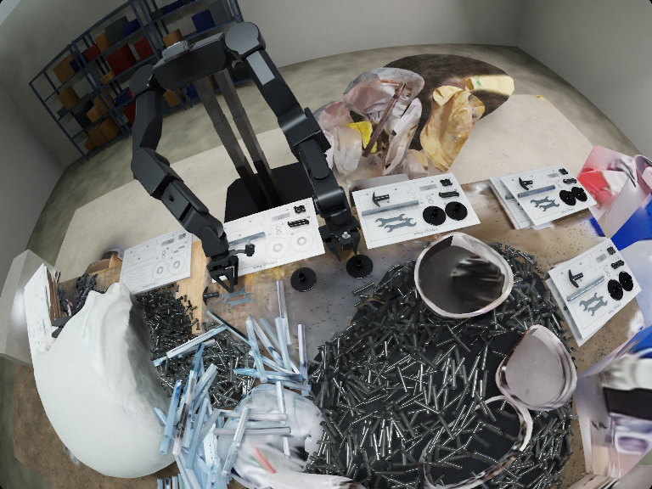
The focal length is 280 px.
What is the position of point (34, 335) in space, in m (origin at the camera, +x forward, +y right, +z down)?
(0.618, -1.138, 0.356)

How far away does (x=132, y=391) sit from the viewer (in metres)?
0.454

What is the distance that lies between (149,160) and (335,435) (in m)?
0.857

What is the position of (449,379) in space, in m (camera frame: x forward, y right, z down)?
(0.490, 0.254, 0.279)

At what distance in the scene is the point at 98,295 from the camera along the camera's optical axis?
56.2 cm

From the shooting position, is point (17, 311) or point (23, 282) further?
point (23, 282)

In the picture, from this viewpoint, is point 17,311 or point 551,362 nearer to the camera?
point 551,362

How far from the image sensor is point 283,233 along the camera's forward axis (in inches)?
34.67

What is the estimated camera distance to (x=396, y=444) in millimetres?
448

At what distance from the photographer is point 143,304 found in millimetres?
805

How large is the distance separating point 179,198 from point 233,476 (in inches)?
28.43

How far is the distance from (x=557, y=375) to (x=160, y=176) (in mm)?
1106

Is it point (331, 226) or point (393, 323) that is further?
point (331, 226)

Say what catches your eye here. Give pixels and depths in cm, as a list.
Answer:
- white sack [89,405]: 37.2 cm
- printed card [556,180]: 77.8 cm

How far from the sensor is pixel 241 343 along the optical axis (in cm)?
70.2

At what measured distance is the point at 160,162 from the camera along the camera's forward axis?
685mm

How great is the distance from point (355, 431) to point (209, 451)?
34.3 cm

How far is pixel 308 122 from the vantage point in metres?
0.749
